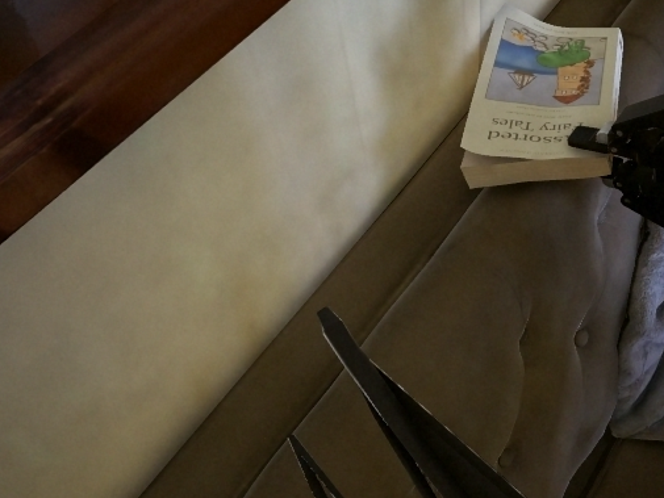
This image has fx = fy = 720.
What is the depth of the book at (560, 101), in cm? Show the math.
Physical span ≈ 13.0 cm
Edge pixels: (473, 94), (617, 107)
Span in the image = √((617 − 473)² + (107 − 94)²) = 145 px
Distance = focal length × physical span / span in the image = 720 × 13.0 / 145 = 64.6 cm
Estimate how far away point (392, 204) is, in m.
0.70
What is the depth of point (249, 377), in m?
0.61
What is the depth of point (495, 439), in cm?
63.9
